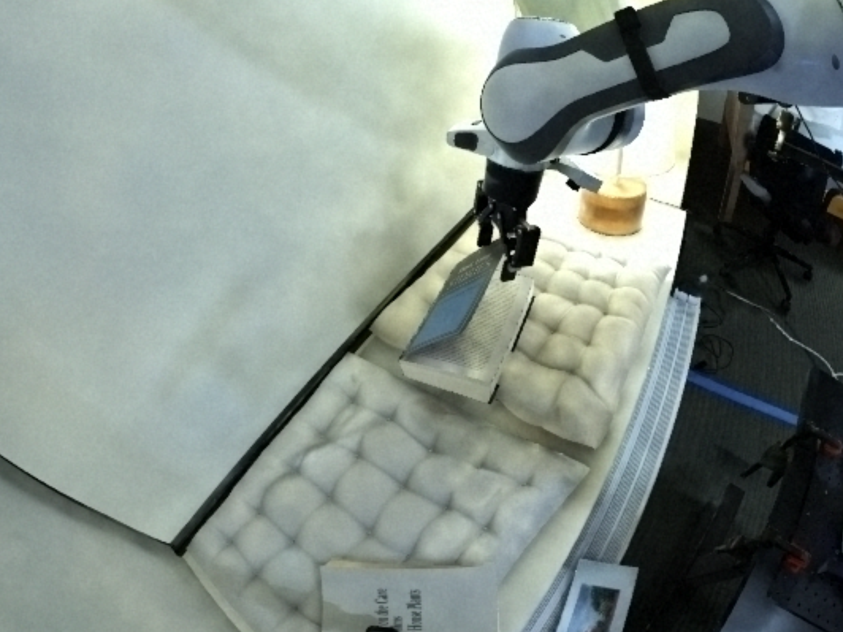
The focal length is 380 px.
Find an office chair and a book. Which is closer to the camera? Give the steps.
Office chair: at (788, 195), depth ≈ 111.6 cm
Book: at (460, 339), depth ≈ 55.5 cm
Compare the depths: 55.5 < 111.6
Answer: book
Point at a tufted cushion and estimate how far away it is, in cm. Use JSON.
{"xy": [599, 325], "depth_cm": 57.8}
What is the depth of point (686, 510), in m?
0.969
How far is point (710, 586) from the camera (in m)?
0.772
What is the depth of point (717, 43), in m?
0.140
